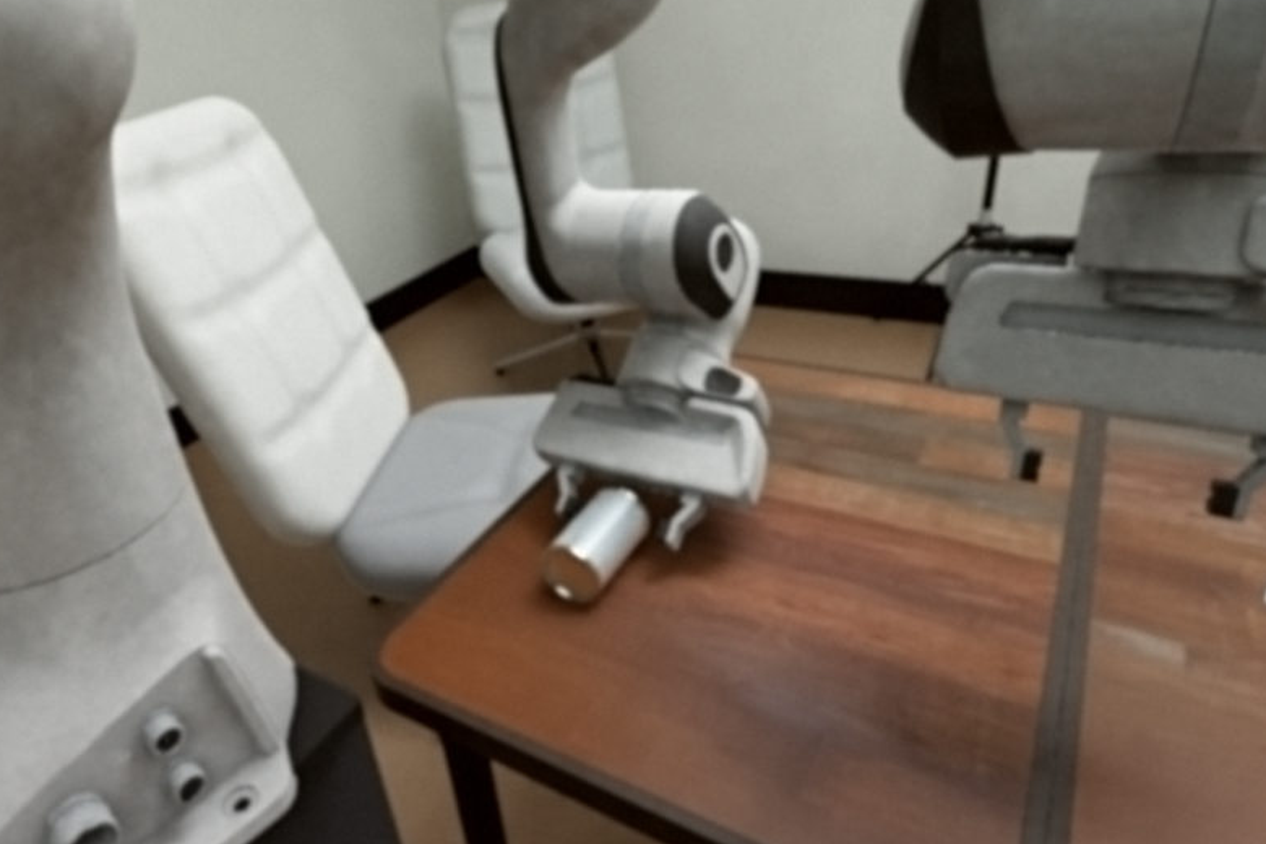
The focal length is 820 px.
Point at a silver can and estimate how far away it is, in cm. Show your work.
Position in the image: (583, 549)
Edges: (555, 590), (637, 500)
Size in pixels = √((637 - 555)² + (590 - 500)²) = 122 px
Real size ≈ 10.2 cm
Depth = focal length × real size / size in pixels = 820 × 10.2 / 122 = 68.6 cm
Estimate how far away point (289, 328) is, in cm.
141.8
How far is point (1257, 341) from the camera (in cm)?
40.2
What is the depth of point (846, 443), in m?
0.811
